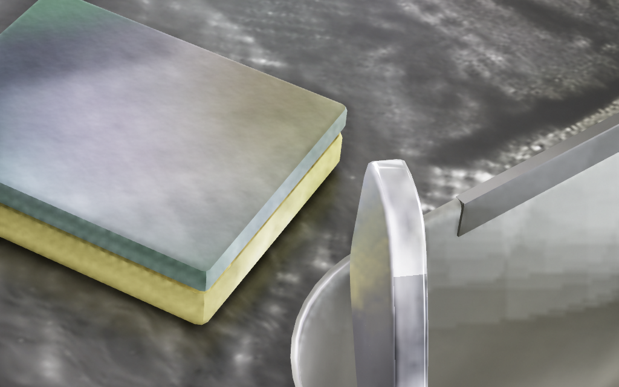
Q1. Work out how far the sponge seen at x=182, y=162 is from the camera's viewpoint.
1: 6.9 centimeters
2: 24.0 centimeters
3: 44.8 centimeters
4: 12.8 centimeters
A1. 3

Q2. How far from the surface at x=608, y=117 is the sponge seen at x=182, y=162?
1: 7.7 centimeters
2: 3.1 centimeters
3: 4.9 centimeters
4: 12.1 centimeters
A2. 4

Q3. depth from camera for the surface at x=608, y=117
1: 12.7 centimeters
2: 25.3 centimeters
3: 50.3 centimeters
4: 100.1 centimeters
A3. 3

